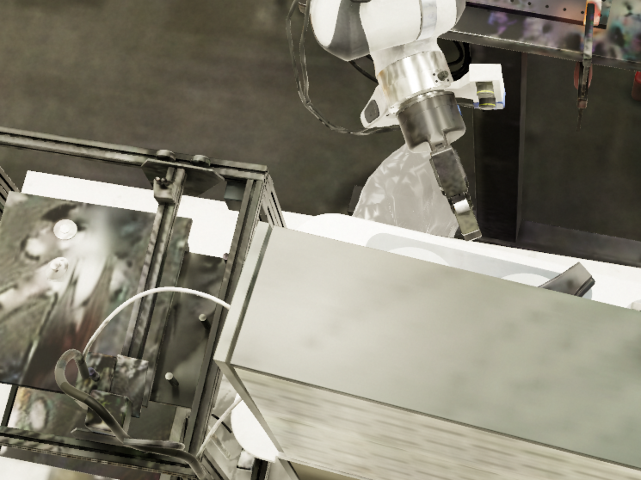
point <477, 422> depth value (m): 1.27
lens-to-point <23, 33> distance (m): 3.46
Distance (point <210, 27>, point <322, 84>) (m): 0.30
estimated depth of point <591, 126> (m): 3.23
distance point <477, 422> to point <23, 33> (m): 2.42
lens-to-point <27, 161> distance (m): 3.34
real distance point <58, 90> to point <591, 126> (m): 1.17
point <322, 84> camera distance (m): 3.33
